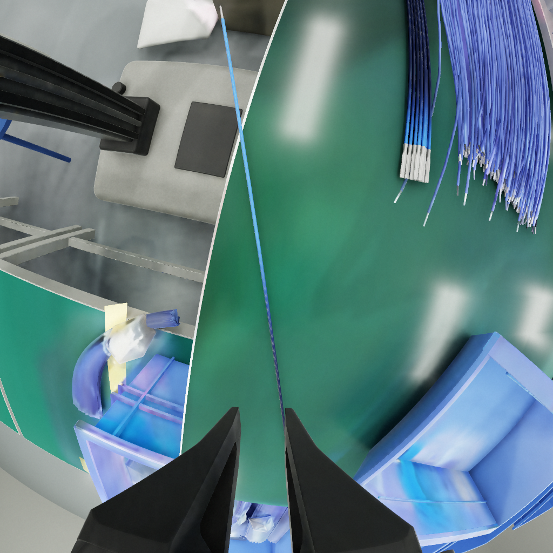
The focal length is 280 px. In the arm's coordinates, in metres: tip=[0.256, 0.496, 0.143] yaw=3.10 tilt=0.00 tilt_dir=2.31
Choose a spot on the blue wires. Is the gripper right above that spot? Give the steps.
Blue wires: at (466, 90)
Going straight down, the gripper lands at: (265, 359)
Error right in the picture ~ 0.107 m
Error up in the picture ~ 0.152 m
Picture right, in the arm's axes = (cos(yaw), sin(yaw)) = (cos(3.10), sin(3.10)) = (-0.999, 0.042)
Picture up, in the arm's axes = (-sin(yaw), cos(yaw)) = (-0.042, -0.999)
Move = error right * picture right + error up * picture up = 0.107 * (-0.999, 0.042) + 0.152 * (-0.042, -0.999) = (-0.113, -0.147) m
Goal = tip + move = (0.256, 0.496) + (-0.113, -0.147) = (0.143, 0.349) m
Distance to move = sqrt((-0.113)**2 + (-0.147)**2) = 0.185 m
Lined up (within 0.02 m)? 0.185 >= 0.02, so no
